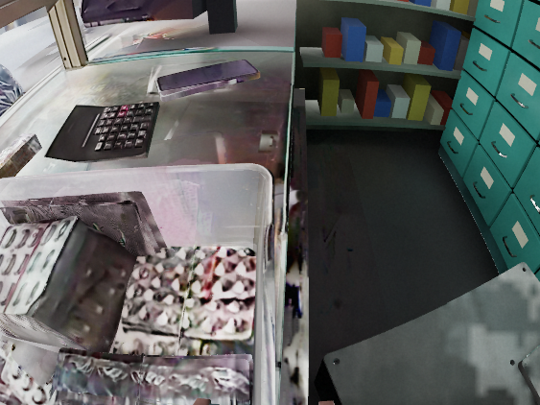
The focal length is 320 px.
**Which of the black calculator at [94, 127] and the large translucent plastic box at [231, 189] is the camera farther from?**
black calculator

**The purple phone at [166, 83] — depth, in millimeters? Leave out the unit.**
478

**Point [442, 104] vs point [75, 289]: how much deeper into the scene is the first, in millimeters? Leave out the unit.**
1224

**What is the distance between the camera and point [386, 333], in millimeters? Leave out the unit.**
534

**Has point [290, 140] got more than 300mm of space between it and the camera?**
yep

**Estimate the distance that separates the black calculator at [94, 127] and point [442, 104]. [millimeters] Leave out the unit.**
1544

**How far into the scene is point [32, 309], counting from the camera, in millimeters? Leave out the unit.**
146

**Give the depth of point [81, 333] relative to the camera. [millimeters] Leave out the unit.**
167

